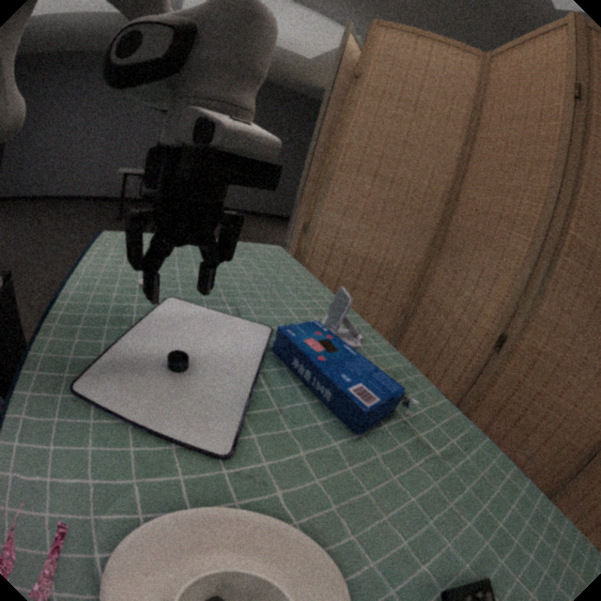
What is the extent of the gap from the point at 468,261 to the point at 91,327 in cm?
90.0

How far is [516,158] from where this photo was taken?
50.6 centimetres

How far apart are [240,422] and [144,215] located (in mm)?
250

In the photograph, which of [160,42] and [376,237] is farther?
[376,237]

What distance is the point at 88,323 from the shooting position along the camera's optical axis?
368 mm

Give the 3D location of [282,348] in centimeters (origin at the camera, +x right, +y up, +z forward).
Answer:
(-2.9, -7.6, 43.4)

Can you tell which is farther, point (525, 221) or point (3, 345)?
point (525, 221)

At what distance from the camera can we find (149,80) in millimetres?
173

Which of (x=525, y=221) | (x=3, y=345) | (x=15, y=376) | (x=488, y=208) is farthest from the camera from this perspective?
(x=488, y=208)

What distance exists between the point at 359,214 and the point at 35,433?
3.318 feet

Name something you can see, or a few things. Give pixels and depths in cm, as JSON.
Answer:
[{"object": "whiteboard", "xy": [205, 422], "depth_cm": 28.8}, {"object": "blue cookie box", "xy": [298, 345], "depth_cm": 40.9}]

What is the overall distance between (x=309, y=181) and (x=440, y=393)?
3.007ft

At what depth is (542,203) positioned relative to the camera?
42.6 centimetres

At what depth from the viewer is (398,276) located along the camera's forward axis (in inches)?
38.19

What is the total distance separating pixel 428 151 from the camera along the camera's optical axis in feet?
2.592

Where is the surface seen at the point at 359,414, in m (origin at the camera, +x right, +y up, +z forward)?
(0.073, -0.142, 0.323)

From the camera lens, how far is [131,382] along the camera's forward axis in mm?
300

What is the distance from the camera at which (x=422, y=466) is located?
0.984ft
